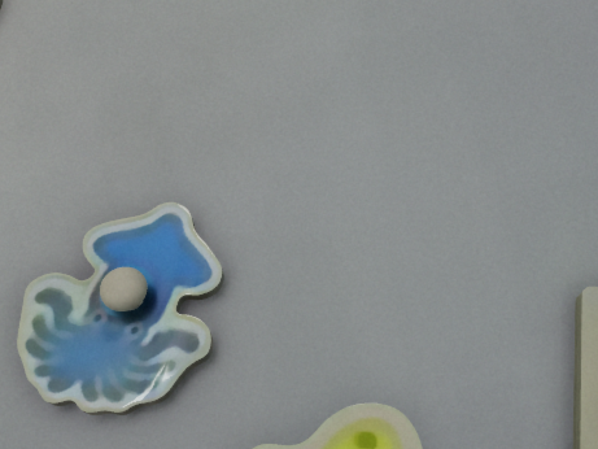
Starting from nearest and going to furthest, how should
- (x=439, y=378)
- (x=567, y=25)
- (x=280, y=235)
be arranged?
1. (x=439, y=378)
2. (x=280, y=235)
3. (x=567, y=25)

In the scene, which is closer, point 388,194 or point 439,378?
point 439,378

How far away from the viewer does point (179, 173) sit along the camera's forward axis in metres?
0.209

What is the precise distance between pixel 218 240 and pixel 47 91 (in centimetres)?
8.7

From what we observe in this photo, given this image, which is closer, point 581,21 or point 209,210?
point 209,210

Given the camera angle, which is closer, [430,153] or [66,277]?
[66,277]

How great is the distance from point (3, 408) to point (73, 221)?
0.058m

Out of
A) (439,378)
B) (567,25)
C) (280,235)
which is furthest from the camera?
(567,25)

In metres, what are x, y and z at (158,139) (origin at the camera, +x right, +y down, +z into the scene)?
(-0.047, -0.029, 0.216)

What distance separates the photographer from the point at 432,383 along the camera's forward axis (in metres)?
0.174

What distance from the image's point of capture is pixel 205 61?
231 millimetres

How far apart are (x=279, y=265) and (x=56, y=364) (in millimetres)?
67

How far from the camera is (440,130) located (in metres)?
0.213

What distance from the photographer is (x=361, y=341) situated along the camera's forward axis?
0.180m

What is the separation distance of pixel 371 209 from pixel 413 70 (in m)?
0.060

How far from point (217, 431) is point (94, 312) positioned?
0.161 feet

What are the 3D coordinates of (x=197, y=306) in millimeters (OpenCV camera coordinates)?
(-29, 24, 187)

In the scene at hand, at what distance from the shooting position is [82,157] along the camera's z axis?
0.213 meters

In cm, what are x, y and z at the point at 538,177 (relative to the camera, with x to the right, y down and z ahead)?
(7.9, -1.6, 20.3)

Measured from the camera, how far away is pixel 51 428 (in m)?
0.173

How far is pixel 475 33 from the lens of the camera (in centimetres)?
23.3

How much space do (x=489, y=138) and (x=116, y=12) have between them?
0.482 ft

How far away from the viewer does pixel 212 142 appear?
215 millimetres
